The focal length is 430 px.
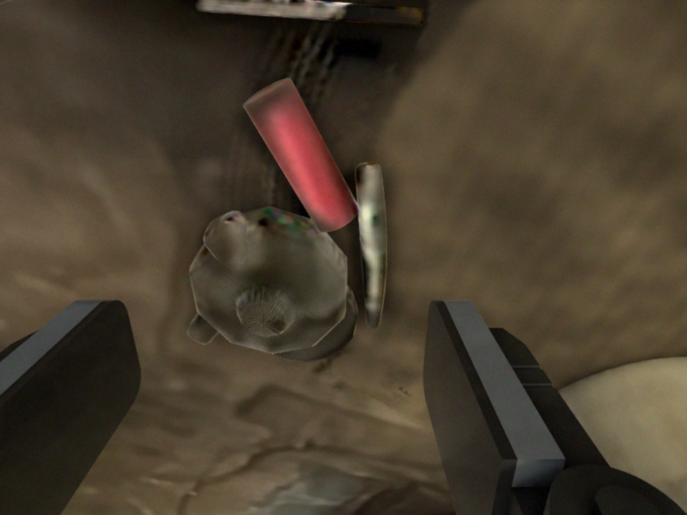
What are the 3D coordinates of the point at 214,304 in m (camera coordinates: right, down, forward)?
(-0.026, 0.010, 0.088)

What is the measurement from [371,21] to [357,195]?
2.9cm

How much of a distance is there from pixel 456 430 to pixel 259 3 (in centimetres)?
7.2

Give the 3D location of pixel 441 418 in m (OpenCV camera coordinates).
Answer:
(0.016, 0.027, 0.070)

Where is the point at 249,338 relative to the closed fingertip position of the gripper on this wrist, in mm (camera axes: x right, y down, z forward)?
(-8, 0, 12)

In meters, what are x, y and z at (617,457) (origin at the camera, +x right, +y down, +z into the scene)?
(0.064, 0.046, 0.099)

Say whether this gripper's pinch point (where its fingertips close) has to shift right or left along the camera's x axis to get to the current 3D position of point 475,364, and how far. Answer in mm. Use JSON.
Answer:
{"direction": "right", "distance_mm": 30}

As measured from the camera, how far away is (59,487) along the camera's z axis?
0.06m

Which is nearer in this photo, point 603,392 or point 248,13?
point 248,13

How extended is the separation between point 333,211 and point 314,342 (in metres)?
0.03

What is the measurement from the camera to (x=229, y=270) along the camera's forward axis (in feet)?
0.27

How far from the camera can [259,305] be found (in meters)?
0.08

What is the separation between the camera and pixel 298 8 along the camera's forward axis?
6.8 centimetres

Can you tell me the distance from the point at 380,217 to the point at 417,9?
3.6 cm

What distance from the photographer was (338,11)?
0.07 meters

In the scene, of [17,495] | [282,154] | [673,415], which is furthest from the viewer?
[673,415]

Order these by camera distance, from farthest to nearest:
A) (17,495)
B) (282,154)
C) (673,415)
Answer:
(673,415)
(282,154)
(17,495)

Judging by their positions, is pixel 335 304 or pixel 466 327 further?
pixel 335 304

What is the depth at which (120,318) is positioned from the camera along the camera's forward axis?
0.256 ft

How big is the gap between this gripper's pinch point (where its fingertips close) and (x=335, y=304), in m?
0.01

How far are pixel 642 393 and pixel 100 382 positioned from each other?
0.399 feet

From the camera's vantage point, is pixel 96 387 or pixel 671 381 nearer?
pixel 96 387

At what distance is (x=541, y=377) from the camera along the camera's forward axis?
0.204 ft

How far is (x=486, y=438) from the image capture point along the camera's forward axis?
0.05 m

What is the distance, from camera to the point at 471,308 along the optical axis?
7.2 cm

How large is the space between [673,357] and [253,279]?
11.2cm

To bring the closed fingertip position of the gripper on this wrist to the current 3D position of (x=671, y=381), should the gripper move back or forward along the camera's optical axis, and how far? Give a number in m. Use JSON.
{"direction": "forward", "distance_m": 0.027}
